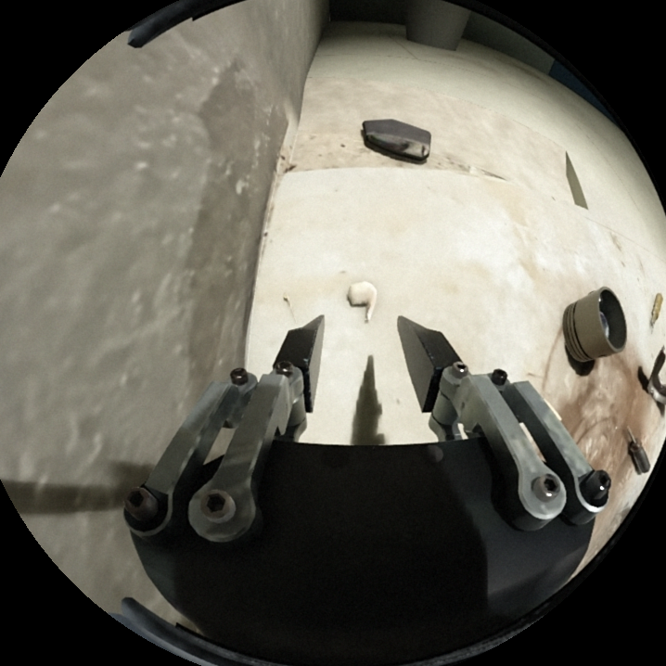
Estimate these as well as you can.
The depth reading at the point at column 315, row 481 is 3.9 cm.
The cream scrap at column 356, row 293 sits 17.8 cm from the camera.
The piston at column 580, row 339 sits 14.5 cm from the camera.
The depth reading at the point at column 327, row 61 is 34.3 cm.
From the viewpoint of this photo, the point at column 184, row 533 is 2.6 cm away.
